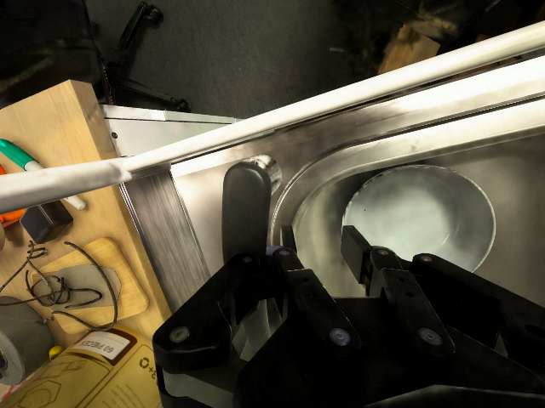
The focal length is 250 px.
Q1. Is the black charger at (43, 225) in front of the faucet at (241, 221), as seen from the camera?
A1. nope

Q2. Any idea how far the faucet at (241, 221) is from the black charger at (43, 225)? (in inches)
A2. It comes to 13.3 in.

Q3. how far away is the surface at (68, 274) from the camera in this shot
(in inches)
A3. Somewhere near 13.9 in.

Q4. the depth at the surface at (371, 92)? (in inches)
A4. Estimated at 6.1 in.

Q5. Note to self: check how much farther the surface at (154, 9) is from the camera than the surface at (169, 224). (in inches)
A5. By about 31.8 in.

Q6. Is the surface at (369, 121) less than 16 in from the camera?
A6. yep

